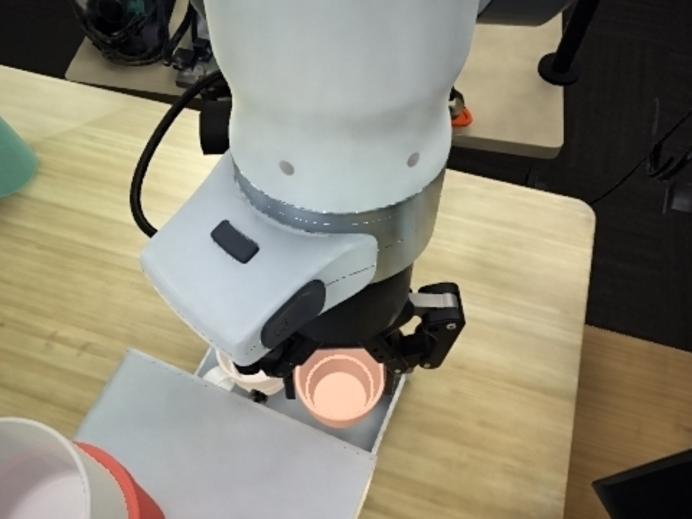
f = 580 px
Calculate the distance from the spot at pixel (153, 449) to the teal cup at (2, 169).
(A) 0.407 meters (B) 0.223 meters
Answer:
A
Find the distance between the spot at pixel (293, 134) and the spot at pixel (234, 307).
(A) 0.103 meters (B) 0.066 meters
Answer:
B
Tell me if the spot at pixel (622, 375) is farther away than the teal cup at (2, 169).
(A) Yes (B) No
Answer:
A
